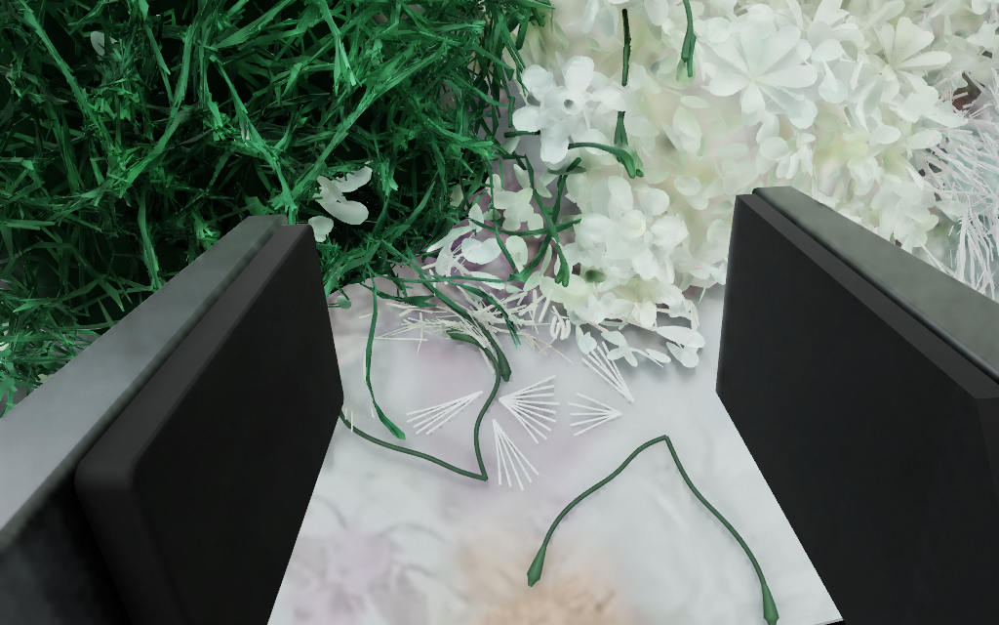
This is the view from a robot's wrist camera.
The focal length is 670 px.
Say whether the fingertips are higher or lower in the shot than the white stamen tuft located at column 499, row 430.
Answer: Higher.
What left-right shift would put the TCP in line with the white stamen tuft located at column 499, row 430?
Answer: 1 mm left.
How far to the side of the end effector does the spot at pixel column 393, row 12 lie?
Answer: 31 mm left.
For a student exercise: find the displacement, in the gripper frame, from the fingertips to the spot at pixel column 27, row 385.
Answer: 155 mm left / 85 mm down / 120 mm forward.
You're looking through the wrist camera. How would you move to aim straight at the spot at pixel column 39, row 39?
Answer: 117 mm left / 20 mm up.
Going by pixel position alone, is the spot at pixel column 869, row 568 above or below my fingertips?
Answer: Below.
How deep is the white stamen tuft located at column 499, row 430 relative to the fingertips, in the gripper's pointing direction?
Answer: 124 mm.
